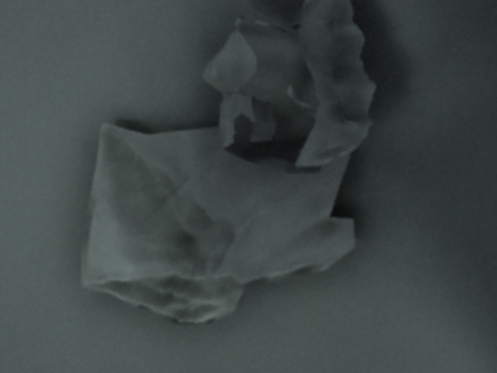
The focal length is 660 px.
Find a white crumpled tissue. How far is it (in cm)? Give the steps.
Location: (268, 110)
Opposite edges: (210, 84), (361, 49)
Apparent size = sqrt((361 - 210)^2 + (84 - 49)^2) = 155 px
Real size ≈ 3.4 cm
Distance = focal length * real size / apparent size = 660 * 3.4 / 155 = 14.5 cm
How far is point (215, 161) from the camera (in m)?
0.179
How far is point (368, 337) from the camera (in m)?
0.194
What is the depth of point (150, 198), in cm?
17.9
